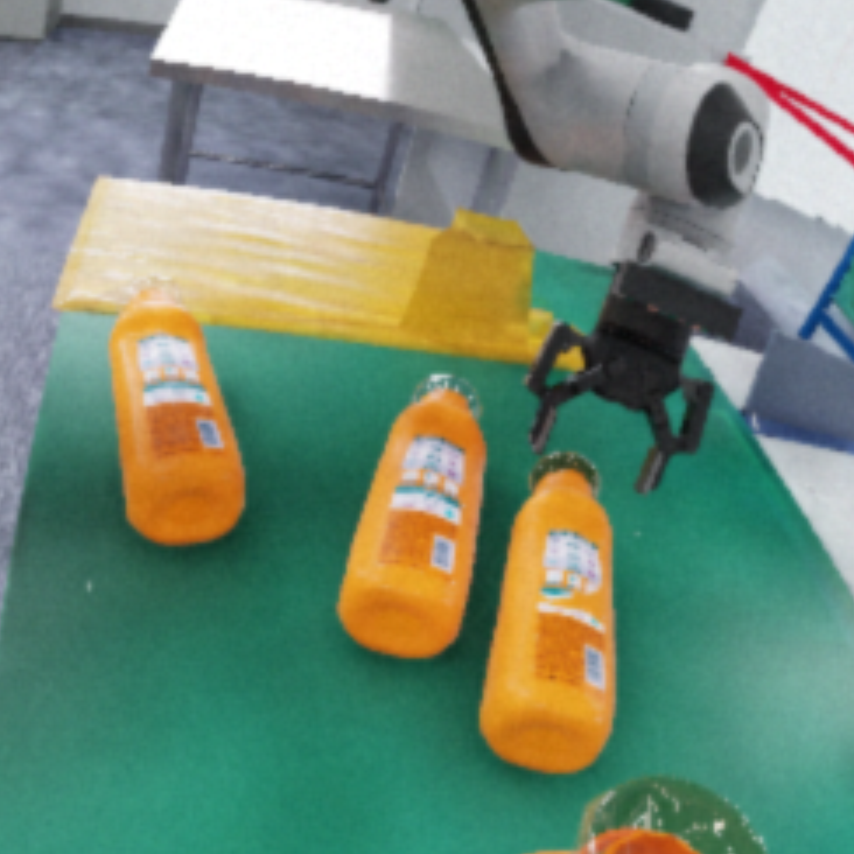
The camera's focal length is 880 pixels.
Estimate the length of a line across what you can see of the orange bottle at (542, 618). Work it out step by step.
Physical size ≈ 8.0 cm
Endpoints: (501, 611), (612, 630)
Apparent size = sqrt((612 - 501)^2 + (630 - 611)^2) = 113 px
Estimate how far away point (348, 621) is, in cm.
58.7
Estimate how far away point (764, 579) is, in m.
0.791
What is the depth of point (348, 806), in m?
0.520
